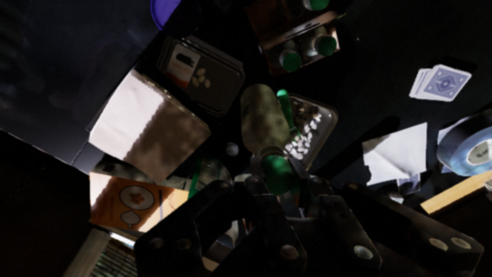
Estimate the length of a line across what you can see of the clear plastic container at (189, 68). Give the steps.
Real span ~ 17.6 cm
Endpoints: (160, 52), (237, 94)
Span in pixels = sqrt((237 - 160)**2 + (94 - 52)**2) = 88 px
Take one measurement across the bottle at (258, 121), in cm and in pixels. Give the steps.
Real span ~ 4.4 cm
Endpoints: (241, 122), (286, 121)
Span in pixels = sqrt((286 - 241)**2 + (122 - 121)**2) = 45 px
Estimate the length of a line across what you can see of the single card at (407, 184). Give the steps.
Real span ~ 6.1 cm
Endpoints: (398, 187), (419, 182)
Span in pixels = sqrt((419 - 398)**2 + (187 - 182)**2) = 22 px
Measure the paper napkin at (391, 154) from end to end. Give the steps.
Real span ~ 16.1 cm
Endpoints: (364, 159), (425, 148)
Span in pixels = sqrt((425 - 364)**2 + (159 - 148)**2) = 62 px
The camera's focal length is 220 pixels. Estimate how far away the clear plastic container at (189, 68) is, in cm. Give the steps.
Distance = focal length * real span / span in pixels = 220 * 17.6 / 88 = 44.0 cm
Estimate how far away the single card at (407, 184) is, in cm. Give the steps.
Distance = focal length * real span / span in pixels = 220 * 6.1 / 22 = 61.0 cm
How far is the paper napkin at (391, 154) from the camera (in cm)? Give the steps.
Distance = focal length * real span / span in pixels = 220 * 16.1 / 62 = 57.1 cm
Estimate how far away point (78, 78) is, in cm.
45.5
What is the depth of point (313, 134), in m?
0.50
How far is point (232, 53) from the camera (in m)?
0.44
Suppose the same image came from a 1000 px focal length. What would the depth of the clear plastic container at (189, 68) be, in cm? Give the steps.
Distance = focal length * real span / span in pixels = 1000 * 17.6 / 88 = 200.0 cm
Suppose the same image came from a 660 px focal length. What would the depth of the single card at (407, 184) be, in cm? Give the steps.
Distance = focal length * real span / span in pixels = 660 * 6.1 / 22 = 183.0 cm
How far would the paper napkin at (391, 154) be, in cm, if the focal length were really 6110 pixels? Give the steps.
Distance = focal length * real span / span in pixels = 6110 * 16.1 / 62 = 1586.6 cm
